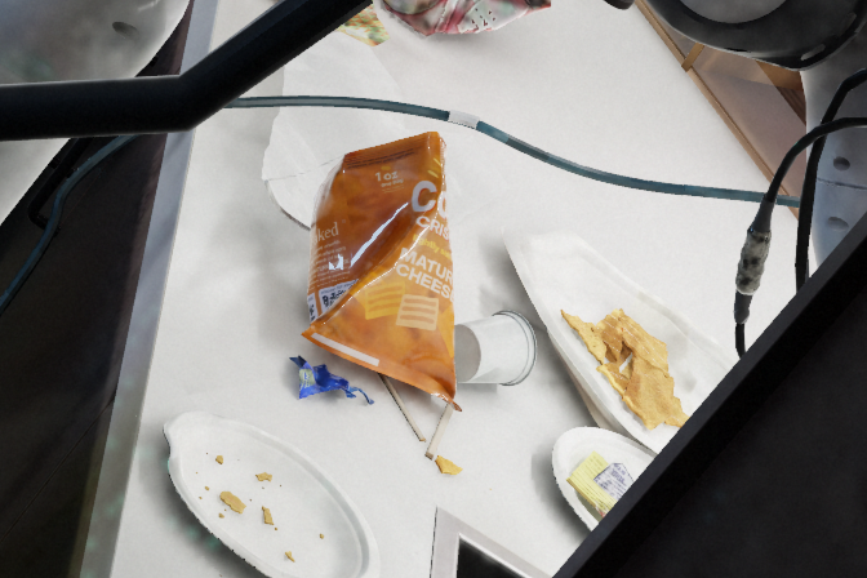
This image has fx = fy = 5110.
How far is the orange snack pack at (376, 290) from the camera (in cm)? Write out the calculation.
Real size ≈ 14.4 cm
Opposite edges: (369, 147), (381, 372)
Size in pixels = √((381 - 369)² + (372 - 147)²) = 225 px
Distance = focal length × real size / size in pixels = 5110 × 14.4 / 225 = 327.0 cm
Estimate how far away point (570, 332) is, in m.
3.37
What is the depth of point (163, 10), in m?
2.46
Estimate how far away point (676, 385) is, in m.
3.40
